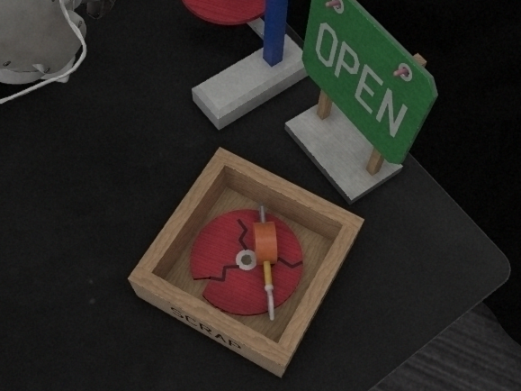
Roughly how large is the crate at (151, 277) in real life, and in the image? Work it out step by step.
Actual size: about 18.4 cm
Opposite edges: (202, 332), (284, 179)
Apparent size = sqrt((284 - 202)^2 + (332 - 179)^2) = 174 px
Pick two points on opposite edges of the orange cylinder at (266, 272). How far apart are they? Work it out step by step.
Actual size: about 12.9 cm
Opposite edges: (262, 200), (270, 319)
Apparent size = sqrt((270 - 262)^2 + (319 - 200)^2) = 119 px
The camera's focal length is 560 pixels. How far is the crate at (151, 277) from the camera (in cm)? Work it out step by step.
Depth = focal length * actual size / apparent size = 560 * 18.4 / 174 = 59.2 cm
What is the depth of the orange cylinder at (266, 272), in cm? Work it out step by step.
Depth = focal length * actual size / apparent size = 560 * 12.9 / 119 = 60.7 cm
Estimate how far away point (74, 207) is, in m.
0.652
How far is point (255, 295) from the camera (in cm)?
60.2
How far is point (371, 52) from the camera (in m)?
0.524
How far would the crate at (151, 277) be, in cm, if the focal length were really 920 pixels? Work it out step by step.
Depth = focal length * actual size / apparent size = 920 * 18.4 / 174 = 97.3 cm
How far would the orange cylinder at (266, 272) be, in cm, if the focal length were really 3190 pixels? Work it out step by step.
Depth = focal length * actual size / apparent size = 3190 * 12.9 / 119 = 345.8 cm
